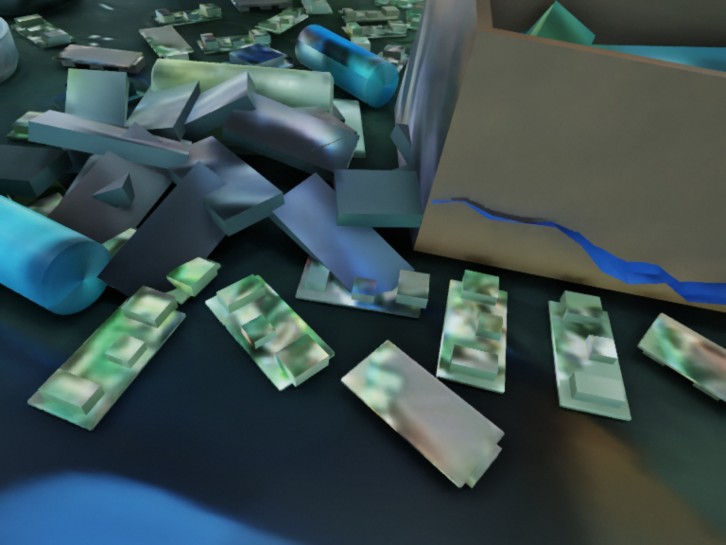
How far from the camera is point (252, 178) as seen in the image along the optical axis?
13.0 cm

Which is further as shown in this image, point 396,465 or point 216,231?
point 216,231

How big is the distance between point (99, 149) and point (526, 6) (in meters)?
0.136

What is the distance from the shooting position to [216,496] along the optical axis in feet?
0.285

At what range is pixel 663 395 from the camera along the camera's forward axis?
0.110 metres

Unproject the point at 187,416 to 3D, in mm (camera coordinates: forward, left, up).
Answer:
(97, 35, -29)

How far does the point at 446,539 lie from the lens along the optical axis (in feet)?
0.279

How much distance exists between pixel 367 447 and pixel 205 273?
0.183 ft

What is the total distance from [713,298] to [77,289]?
5.96 inches

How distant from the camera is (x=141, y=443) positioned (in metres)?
0.093

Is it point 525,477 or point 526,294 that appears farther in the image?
point 526,294

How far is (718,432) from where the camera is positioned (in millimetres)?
105

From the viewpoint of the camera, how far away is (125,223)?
0.420 feet

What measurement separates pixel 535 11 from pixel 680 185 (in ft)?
0.278

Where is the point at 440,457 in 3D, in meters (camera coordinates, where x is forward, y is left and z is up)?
(0.091, -0.015, -0.034)

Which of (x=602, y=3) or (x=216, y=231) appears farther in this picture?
(x=602, y=3)

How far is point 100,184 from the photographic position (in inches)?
4.98
